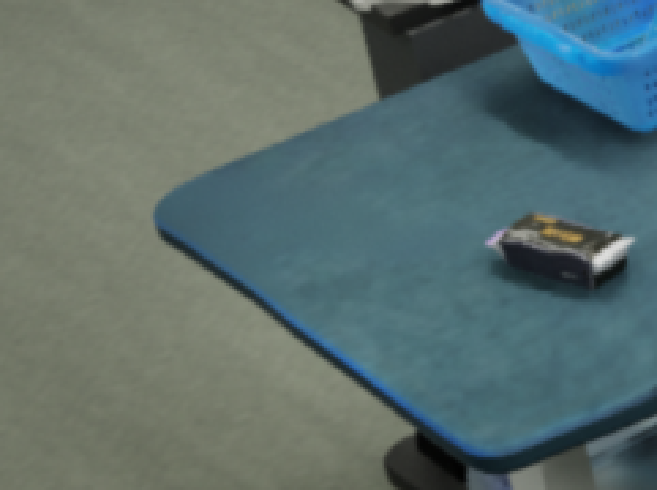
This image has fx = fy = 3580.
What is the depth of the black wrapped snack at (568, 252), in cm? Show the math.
Real span ≈ 12.0 cm
Edge pixels: (499, 232), (625, 269)
Apparent span = √((625 - 499)² + (269 - 232)²) = 131 px
Distance = focal length · real span / apparent span = 3580 · 12.0 / 131 = 327.9 cm
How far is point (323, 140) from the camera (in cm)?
348.5
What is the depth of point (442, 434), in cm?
292.3
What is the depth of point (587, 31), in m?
3.521
